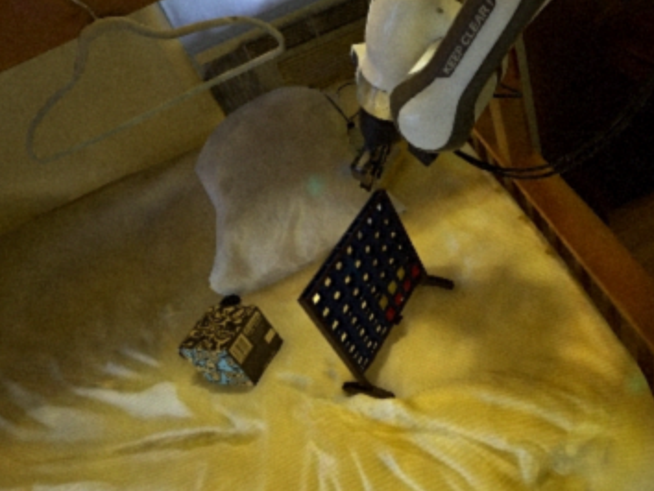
Query: What's the as-the-crow-flies distance from pixel [595, 246] to the patterned cube box at [237, 333]?
A) 0.65 m
B) 0.30 m
Result: A
Query: Tell me the distance between the camera and pixel [80, 419].
A) 2.50 m
B) 0.59 m
C) 1.21 m
Result: C
Query: Depth ordering question: the patterned cube box at [237, 333] in front of the white pillow at [298, 187] relative to the camera?
A) Yes
B) No
Result: A
Query: Estimate the camera's range to the clothes hanger at [87, 37].
A) 0.19 m
B) 0.40 m
C) 0.87 m
D) 1.90 m
Result: C
Query: What's the as-the-crow-flies distance from the white pillow at [298, 187] to the clothes hanger at [87, 37]?
A) 0.82 m
B) 0.53 m
Result: B
Query: Next, the distance between pixel [130, 76] and pixel [573, 362].
A) 1.72 m
B) 0.97 m
Result: A
